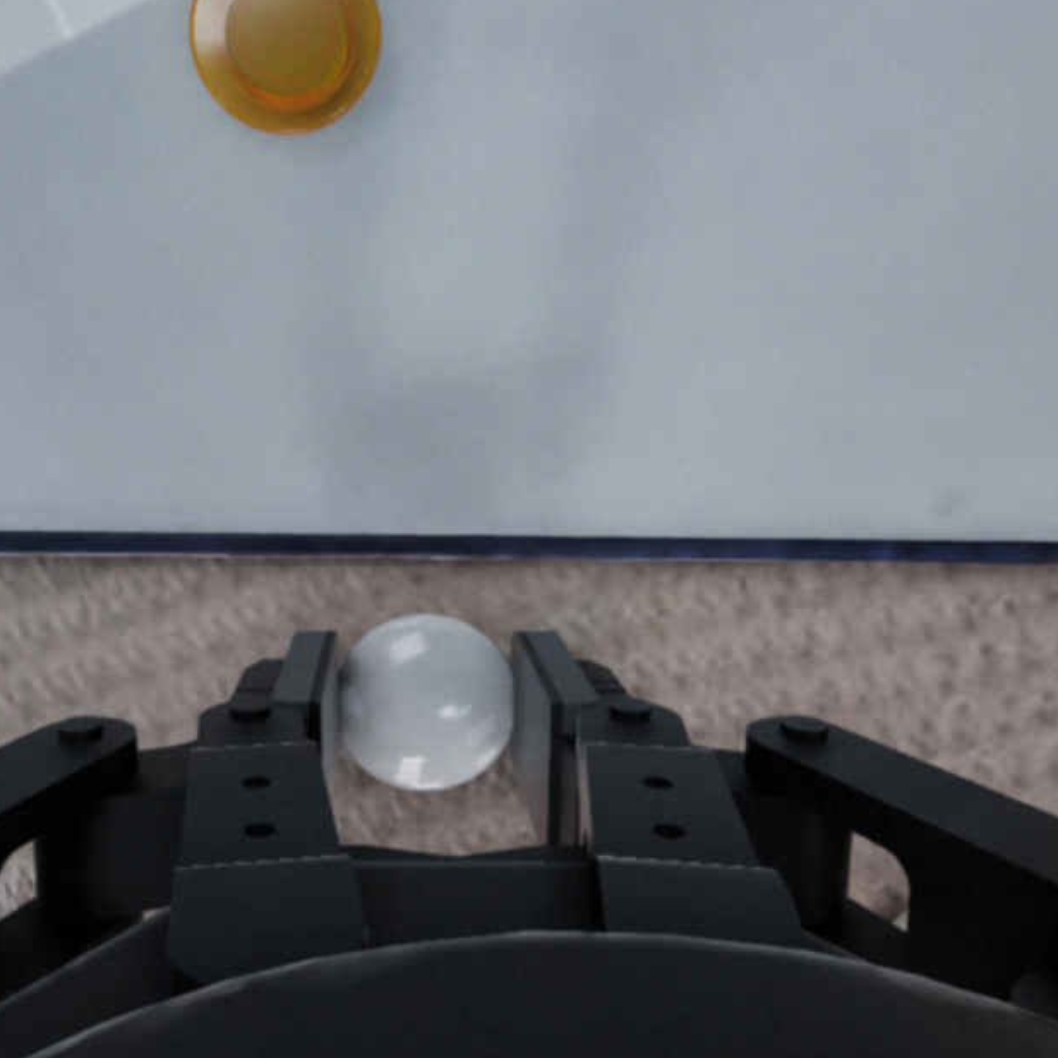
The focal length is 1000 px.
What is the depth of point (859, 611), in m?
0.186
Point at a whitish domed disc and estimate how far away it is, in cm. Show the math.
Position in the image: (424, 719)
Edges: (337, 702), (514, 702)
Apparent size = 514 - 337 = 177 px
Real size ~ 2.8 cm
Depth = focal length * real size / apparent size = 1000 * 2.8 / 177 = 15.8 cm
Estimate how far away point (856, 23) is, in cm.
16.5
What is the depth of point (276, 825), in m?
0.079
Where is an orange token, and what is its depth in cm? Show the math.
Position in the image: (300, 64)
Edges: (192, 49), (380, 49)
Apparent size = 380 - 192 = 188 px
Real size ~ 3.0 cm
Depth = focal length * real size / apparent size = 1000 * 3.0 / 188 = 16.0 cm
